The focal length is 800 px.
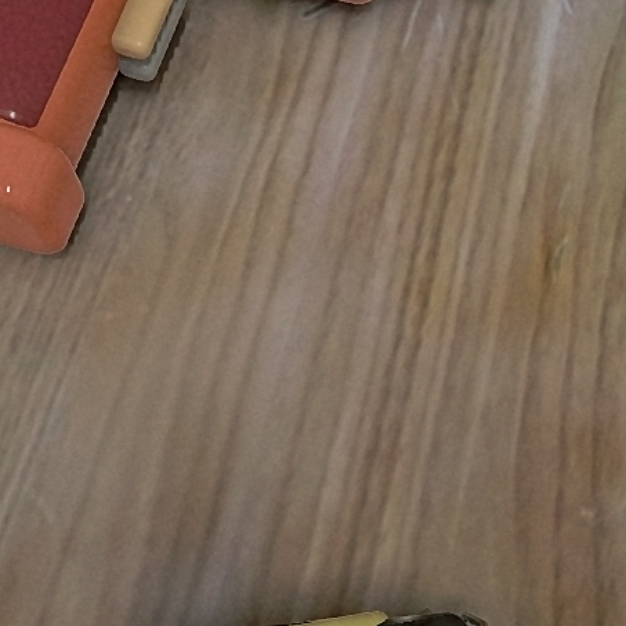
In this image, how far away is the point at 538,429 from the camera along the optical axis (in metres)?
0.187

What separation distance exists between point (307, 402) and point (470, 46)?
116 mm

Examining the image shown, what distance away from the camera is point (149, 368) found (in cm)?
19.0

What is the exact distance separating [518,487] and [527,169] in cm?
8.5

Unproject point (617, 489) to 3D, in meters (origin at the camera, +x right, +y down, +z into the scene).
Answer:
(0.069, 0.040, 0.182)

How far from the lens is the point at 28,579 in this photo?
0.169m

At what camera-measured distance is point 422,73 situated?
0.746 feet

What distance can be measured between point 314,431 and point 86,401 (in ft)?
0.177

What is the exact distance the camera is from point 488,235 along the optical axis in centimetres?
20.7

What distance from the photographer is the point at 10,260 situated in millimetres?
200

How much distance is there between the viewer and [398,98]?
0.734 ft

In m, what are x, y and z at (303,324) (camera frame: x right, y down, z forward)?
(-0.002, 0.003, 0.196)

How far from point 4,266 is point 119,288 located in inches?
1.17

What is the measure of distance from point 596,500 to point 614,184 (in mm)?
85

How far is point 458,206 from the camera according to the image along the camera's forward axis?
211mm

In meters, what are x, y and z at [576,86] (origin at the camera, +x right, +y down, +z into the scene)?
(0.073, -0.063, 0.227)

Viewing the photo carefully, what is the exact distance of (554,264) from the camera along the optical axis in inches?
8.06

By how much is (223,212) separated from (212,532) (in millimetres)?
81
